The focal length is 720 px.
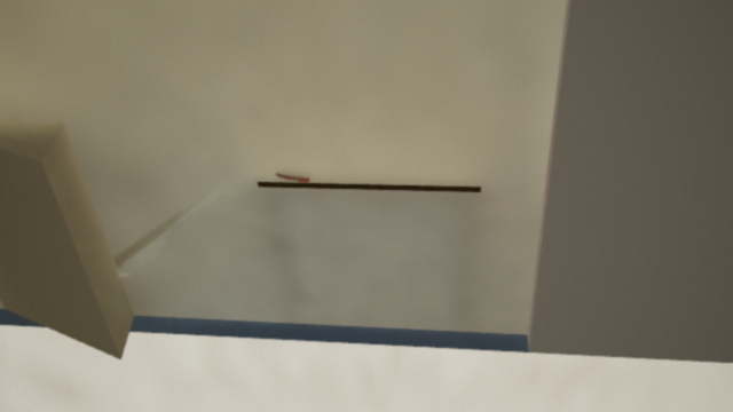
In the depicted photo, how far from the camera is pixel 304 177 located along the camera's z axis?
107.08 inches
